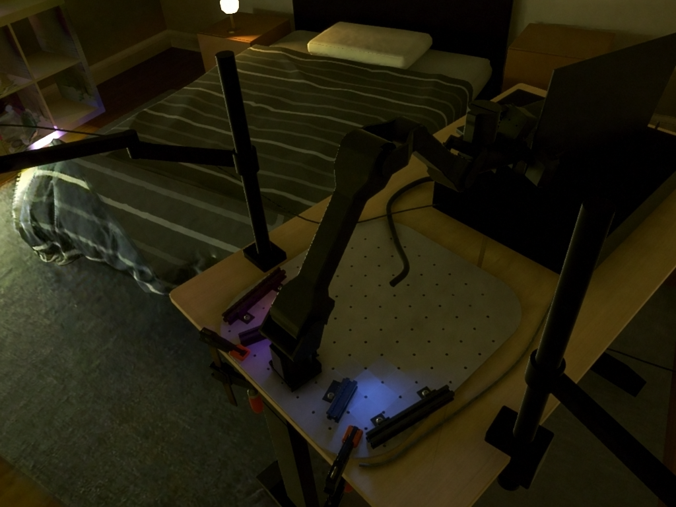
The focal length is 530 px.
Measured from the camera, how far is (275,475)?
159.6 centimetres

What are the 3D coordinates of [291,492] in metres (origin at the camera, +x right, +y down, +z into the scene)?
(-0.128, 0.660, 1.471)

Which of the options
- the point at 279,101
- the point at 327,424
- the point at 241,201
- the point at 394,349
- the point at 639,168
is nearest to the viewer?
the point at 327,424

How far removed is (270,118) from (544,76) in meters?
1.409

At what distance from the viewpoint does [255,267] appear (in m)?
1.086

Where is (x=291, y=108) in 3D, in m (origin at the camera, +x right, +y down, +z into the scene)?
(-0.235, -0.732, 2.694)

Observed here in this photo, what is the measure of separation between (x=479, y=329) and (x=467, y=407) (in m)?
0.154

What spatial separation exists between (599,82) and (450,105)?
1675mm

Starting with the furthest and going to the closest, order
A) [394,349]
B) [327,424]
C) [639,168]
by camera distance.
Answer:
[639,168]
[394,349]
[327,424]

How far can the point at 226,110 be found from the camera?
2714mm

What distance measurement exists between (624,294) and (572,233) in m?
0.148

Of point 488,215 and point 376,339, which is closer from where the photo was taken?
point 376,339

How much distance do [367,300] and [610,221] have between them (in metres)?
0.552

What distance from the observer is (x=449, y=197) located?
44.77 inches

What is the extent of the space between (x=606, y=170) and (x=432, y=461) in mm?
722

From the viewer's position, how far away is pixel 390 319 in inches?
37.62

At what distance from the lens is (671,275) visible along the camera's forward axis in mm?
2128

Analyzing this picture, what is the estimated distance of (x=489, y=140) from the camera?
3.069 ft

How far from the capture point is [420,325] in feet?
3.089

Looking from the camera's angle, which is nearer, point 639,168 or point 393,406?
point 393,406

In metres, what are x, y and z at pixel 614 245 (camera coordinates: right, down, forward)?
(0.536, -0.015, 1.035)

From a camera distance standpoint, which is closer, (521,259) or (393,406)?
(393,406)

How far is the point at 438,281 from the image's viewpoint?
3.338ft
